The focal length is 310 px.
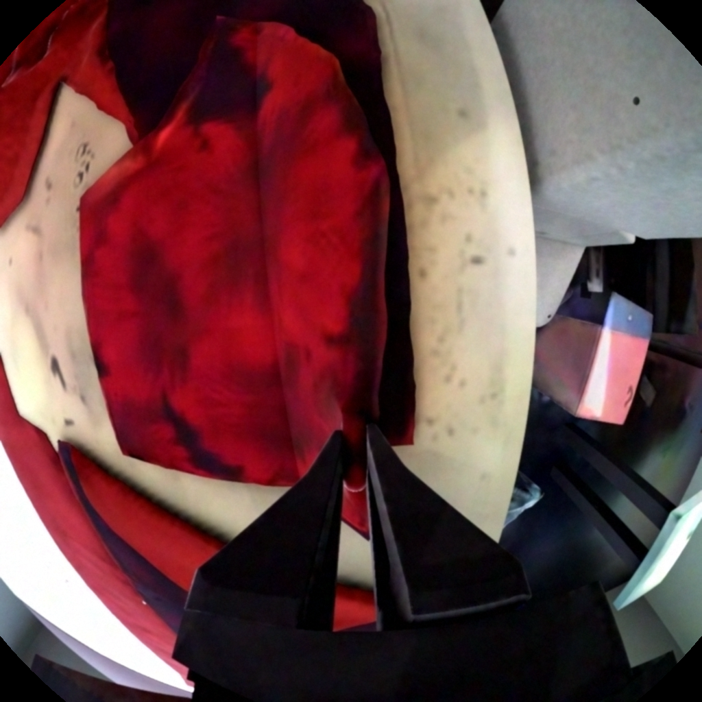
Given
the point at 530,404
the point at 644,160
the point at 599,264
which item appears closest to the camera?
the point at 644,160

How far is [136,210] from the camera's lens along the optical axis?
13.4 cm

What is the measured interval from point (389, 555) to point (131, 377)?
0.181 meters

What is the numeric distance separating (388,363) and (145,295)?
13.9cm

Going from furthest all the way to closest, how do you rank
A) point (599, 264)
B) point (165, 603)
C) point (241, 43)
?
1. point (599, 264)
2. point (165, 603)
3. point (241, 43)

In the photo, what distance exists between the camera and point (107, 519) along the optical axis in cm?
17.5

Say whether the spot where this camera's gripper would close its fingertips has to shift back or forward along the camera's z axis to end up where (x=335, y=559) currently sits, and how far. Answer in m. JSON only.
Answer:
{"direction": "back", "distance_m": 0.030}

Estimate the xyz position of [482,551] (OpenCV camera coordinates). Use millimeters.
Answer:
(21, 32, 40)

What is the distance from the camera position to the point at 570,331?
62.8 cm

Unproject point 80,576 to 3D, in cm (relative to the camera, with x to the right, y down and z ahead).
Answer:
(-38.1, 31.8, 23.4)

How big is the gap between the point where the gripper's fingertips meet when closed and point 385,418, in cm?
5.4

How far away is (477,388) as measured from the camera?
162mm

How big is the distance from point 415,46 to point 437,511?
0.716 feet

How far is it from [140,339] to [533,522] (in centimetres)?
178.0

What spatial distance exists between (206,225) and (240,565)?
14.9 centimetres

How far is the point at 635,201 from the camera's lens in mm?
110

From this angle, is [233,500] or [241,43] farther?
[233,500]

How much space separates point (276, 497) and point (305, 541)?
0.492 ft

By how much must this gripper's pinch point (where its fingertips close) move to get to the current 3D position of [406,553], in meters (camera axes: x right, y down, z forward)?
(0.007, 0.000, -0.070)

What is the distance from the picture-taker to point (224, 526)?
18.9 cm

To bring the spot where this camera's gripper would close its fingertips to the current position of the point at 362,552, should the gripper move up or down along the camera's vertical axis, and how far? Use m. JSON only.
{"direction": "down", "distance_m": 0.113}

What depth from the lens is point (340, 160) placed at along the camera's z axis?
9.3 cm

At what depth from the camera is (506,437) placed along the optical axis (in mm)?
170

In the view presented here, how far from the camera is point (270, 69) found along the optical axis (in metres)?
0.108

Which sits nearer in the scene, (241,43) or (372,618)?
(241,43)

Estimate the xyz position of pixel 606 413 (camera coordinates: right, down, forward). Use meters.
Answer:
(0.614, 0.151, 0.562)

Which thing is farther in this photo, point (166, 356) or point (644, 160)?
point (166, 356)
